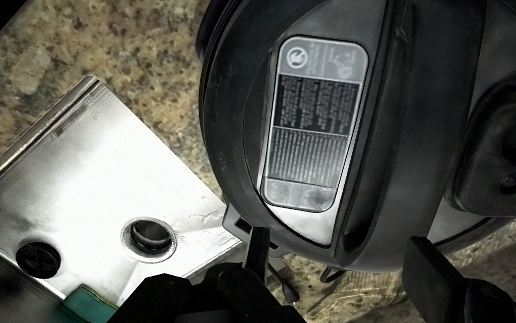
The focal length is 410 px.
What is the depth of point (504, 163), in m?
0.228
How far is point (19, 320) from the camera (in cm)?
78.2
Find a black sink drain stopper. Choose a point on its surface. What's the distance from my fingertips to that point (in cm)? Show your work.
Where the fingertips would meet: pixel (334, 248), depth ≈ 16.8 cm
Black sink drain stopper: pixel (38, 262), depth ≈ 79.6 cm
Ahead = object depth - fingertip depth = 79.6 - 16.8 = 62.8 cm
Right of the fingertips ≈ -45.4 cm
Down from the fingertips ≈ 15.8 cm
Distance = √(ahead² + right² + down²) = √(62.8² + (-45.4)² + 15.8²) = 79.1 cm
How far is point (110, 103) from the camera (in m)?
0.650
